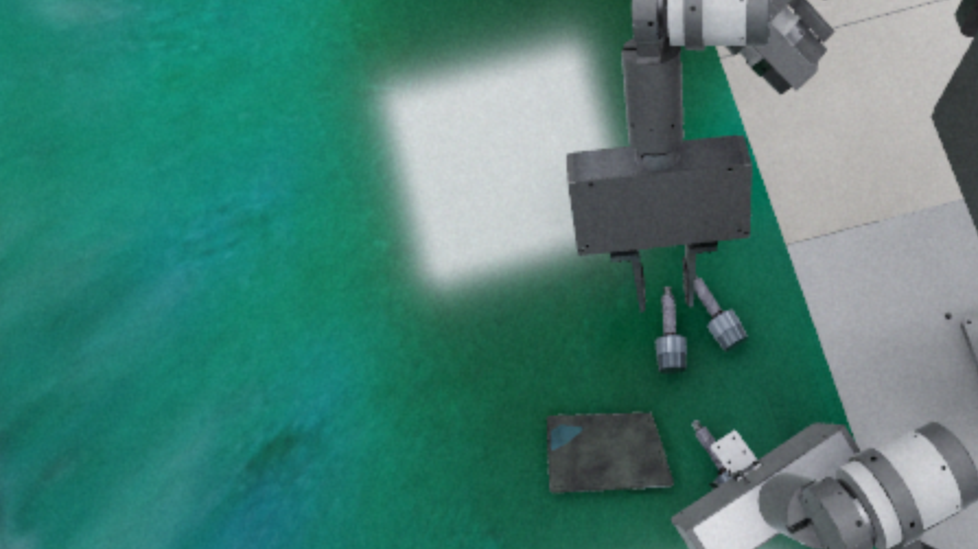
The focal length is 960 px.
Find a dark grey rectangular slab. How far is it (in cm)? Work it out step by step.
Pixel: (611, 458)
Edge pixels: (547, 454), (662, 448)
Apparent size = √((662 − 547)² + (454 − 448)²) = 115 px
Physical size ≈ 11.8 cm
Distance = focal length × physical size ÷ apparent size = 960 × 11.8 ÷ 115 = 98.5 cm
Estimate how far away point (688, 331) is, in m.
1.03
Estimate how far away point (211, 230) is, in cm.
107.9
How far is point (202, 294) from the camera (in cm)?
105.7
